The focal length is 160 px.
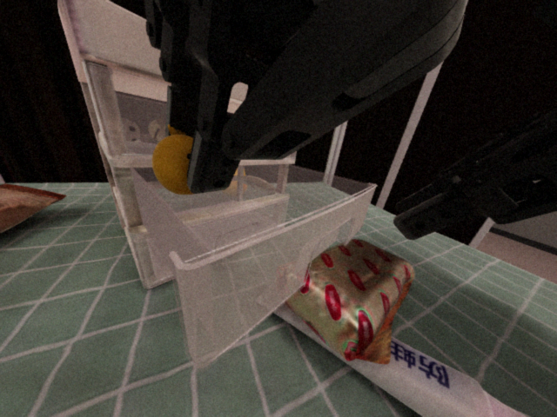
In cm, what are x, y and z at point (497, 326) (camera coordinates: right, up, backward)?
(23.9, -12.9, -17.8)

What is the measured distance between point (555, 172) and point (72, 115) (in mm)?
773

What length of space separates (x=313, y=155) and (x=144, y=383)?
0.765 meters

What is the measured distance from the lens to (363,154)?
0.824m

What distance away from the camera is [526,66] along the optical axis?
68.6cm

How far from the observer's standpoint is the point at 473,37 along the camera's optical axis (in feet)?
2.358

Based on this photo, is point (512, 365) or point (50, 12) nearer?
point (512, 365)

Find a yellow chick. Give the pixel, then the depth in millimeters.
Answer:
[175, 173], 86 millimeters

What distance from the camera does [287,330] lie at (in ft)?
0.485

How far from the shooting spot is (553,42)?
0.643 metres

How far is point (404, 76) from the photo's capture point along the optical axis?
36 millimetres

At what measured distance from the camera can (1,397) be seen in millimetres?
94

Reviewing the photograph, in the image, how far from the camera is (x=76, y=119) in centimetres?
42.7

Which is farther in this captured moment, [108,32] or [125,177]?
[125,177]

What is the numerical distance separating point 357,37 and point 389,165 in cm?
116.9

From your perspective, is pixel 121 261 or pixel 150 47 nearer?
pixel 150 47

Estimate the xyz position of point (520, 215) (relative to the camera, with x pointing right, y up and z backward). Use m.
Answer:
(0.123, -0.004, -0.083)

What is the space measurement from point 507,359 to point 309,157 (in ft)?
2.292

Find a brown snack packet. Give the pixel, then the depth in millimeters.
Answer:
(24, 206), 214 millimeters
